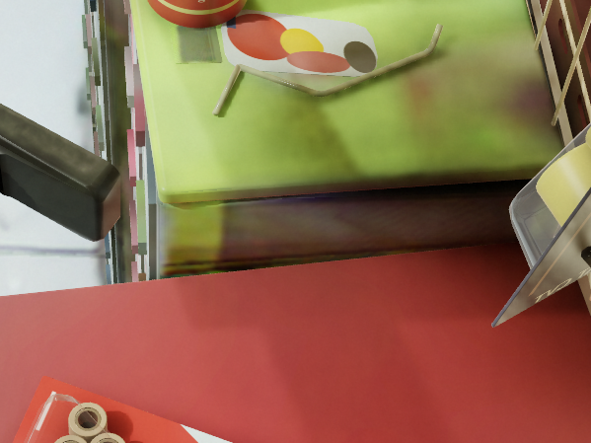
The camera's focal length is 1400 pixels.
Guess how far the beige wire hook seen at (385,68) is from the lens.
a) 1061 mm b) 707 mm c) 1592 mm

b

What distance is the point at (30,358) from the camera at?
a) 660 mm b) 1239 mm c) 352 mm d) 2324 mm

a

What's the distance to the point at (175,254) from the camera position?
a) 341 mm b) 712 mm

b

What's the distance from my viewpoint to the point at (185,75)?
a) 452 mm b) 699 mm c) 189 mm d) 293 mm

b

